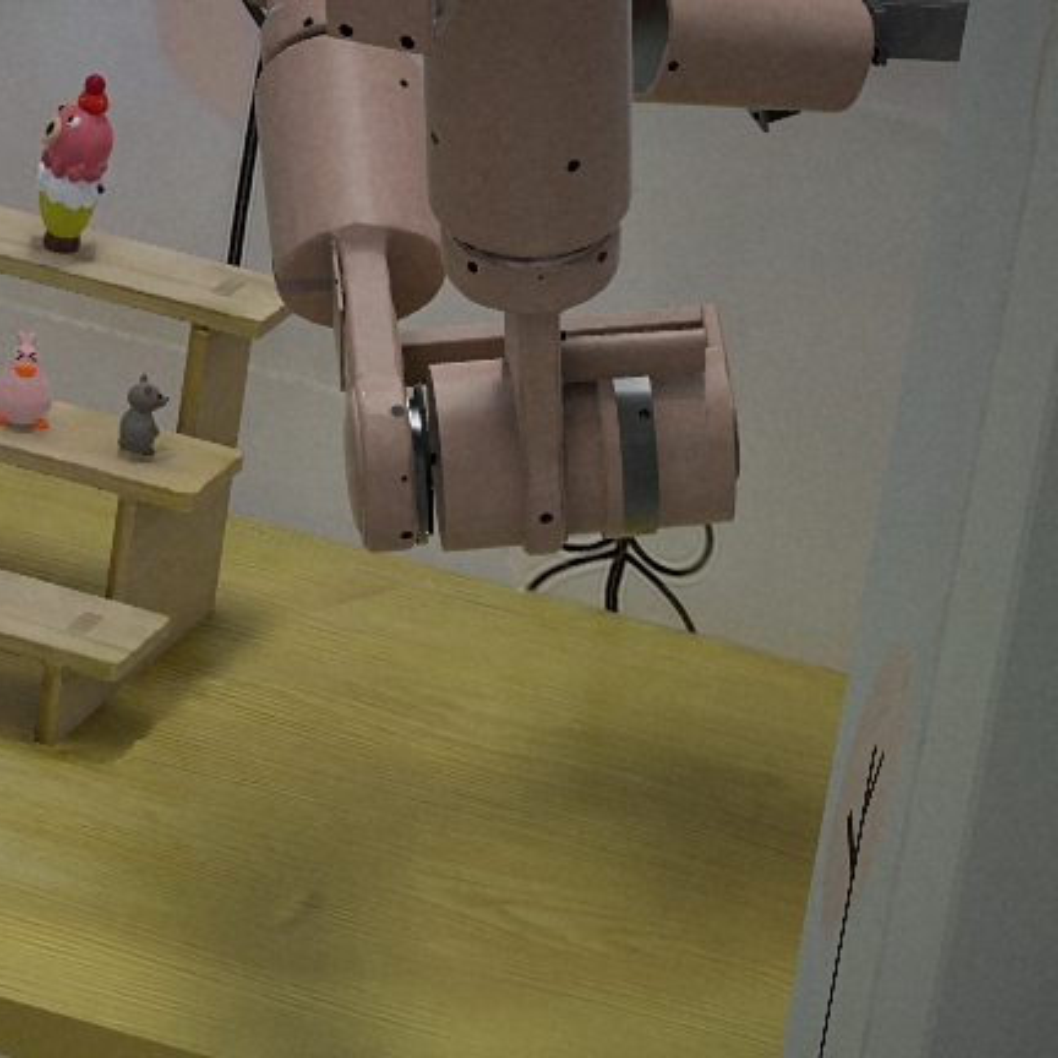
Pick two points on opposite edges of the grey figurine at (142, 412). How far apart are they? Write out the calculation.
True size ≈ 3.3 cm
Endpoints: (132, 452), (151, 383)
Apparent size = √((151 − 132)² + (452 − 383)²) = 72 px
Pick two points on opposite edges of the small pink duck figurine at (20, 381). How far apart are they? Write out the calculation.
True size ≈ 4.1 cm
Endpoints: (20, 331), (20, 423)
Apparent size = 423 − 331 = 92 px
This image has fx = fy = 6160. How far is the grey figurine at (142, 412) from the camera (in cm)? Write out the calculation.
Distance = focal length × true size ÷ apparent size = 6160 × 3.3 ÷ 72 = 282.3 cm
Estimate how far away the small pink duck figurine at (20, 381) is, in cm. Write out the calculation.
Distance = focal length × true size ÷ apparent size = 6160 × 4.1 ÷ 92 = 274.5 cm
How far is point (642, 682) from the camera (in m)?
2.808
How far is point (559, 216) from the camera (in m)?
2.167
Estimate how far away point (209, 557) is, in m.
2.800
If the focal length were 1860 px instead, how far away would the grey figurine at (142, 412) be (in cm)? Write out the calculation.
Distance = focal length × true size ÷ apparent size = 1860 × 3.3 ÷ 72 = 85.2 cm
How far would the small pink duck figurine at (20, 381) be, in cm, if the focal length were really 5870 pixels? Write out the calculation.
Distance = focal length × true size ÷ apparent size = 5870 × 4.1 ÷ 92 = 261.6 cm
